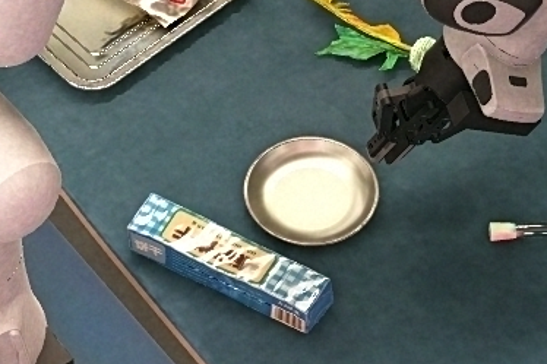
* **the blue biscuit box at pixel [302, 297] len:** 0.2 metres.
